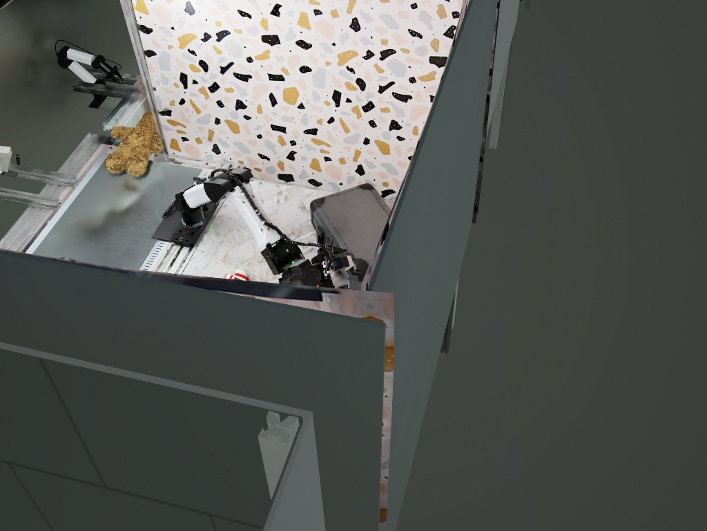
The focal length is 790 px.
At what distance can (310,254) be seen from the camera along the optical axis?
7.743 feet

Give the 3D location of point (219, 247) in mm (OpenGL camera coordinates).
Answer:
(-405, 55, -2395)

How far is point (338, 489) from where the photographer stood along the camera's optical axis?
1.266 metres

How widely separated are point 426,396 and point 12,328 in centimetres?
112.3

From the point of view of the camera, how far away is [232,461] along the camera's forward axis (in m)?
1.010

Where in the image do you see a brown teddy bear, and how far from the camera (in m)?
[130,148], 2.641 m

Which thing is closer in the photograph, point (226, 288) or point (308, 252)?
point (226, 288)

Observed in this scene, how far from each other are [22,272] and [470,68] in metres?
0.999

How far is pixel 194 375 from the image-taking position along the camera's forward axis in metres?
1.137

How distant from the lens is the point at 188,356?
1.104 meters

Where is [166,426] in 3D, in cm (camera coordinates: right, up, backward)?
(-23.4, -20.1, -98.9)

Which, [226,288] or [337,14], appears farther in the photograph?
[337,14]

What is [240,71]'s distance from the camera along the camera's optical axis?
2413 millimetres

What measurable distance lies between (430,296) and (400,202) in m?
0.620

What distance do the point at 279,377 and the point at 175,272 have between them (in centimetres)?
132.5

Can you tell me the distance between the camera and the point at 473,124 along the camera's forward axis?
195.2 centimetres

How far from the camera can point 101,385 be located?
3.148ft

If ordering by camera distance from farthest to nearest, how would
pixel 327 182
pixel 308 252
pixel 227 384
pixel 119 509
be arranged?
pixel 327 182 > pixel 308 252 > pixel 119 509 > pixel 227 384
